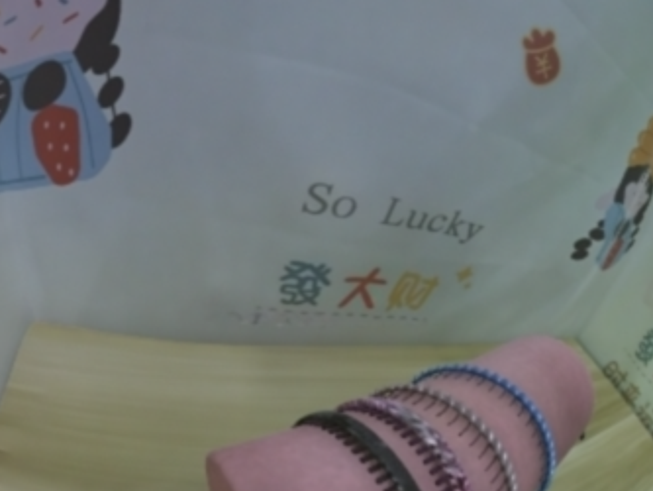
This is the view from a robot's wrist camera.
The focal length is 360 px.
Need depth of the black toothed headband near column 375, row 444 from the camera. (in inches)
5.1
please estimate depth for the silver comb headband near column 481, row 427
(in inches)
5.8
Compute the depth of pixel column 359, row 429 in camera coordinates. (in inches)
5.5
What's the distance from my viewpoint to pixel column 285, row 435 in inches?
5.8
